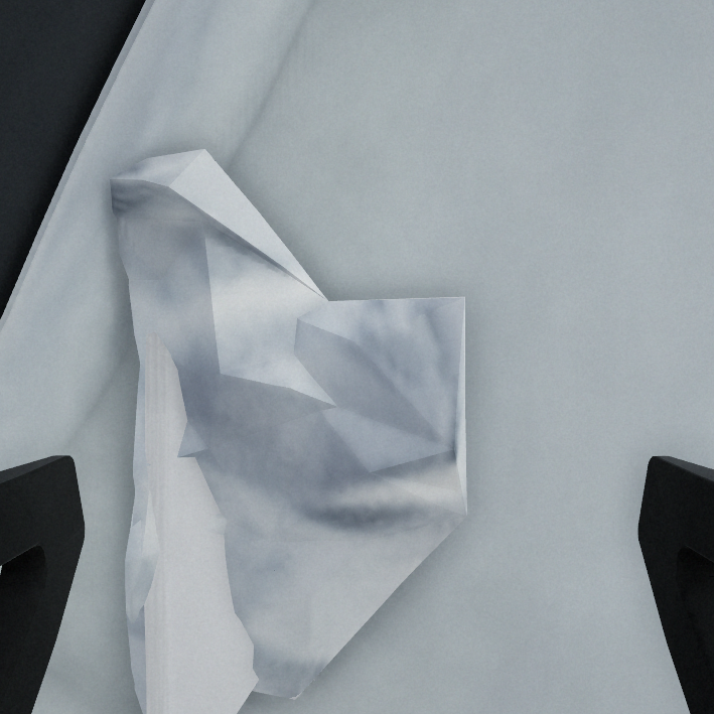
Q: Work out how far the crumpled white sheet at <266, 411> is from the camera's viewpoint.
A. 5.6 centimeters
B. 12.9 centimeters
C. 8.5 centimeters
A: B
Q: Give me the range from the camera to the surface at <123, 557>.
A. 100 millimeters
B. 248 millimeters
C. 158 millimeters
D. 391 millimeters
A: C
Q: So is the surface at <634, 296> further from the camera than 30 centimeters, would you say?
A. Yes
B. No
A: B
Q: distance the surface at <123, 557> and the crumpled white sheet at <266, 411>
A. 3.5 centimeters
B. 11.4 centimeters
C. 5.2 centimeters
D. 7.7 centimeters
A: C
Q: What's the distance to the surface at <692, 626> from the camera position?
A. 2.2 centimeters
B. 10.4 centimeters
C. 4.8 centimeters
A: B
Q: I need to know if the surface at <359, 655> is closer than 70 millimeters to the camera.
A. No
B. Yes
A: A
